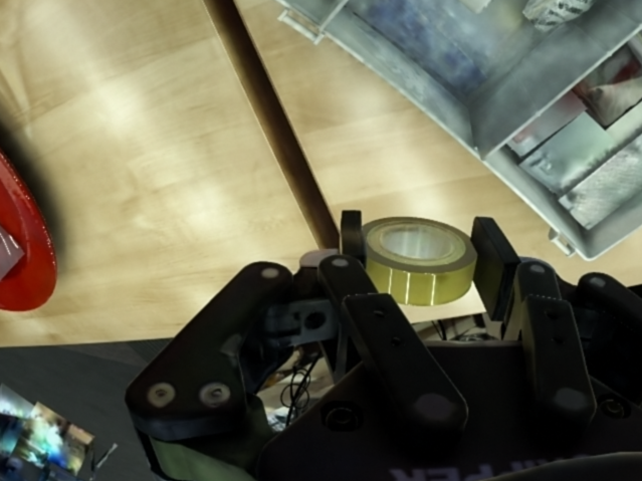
<question>Where along the depth axis is the spot at (247, 404), counting from the camera? I need it in cm. Leave out the unit.</question>
<answer>8.7</answer>
<question>Quick one: depth of the spot at (141, 88)? I need it in cm. Leave out the unit.</question>
<answer>25.0</answer>
<question>What is the depth value of the spot at (344, 195)? I need it in cm. Leave out the unit.</question>
<answer>28.4</answer>
<question>Find which of the spot at (226, 415) and the spot at (309, 107) lies farther from the camera.</question>
<answer>spot at (309, 107)</answer>
<question>How far apart are the spot at (141, 88) and the spot at (309, 107) in real space, point to point? I need it in cm. Leave out the unit.</question>
<answer>10.1</answer>
<question>Tell me the distance from the viewpoint to the spot at (557, 49). I need it in cm. Leave out the unit.</question>
<answer>18.2</answer>
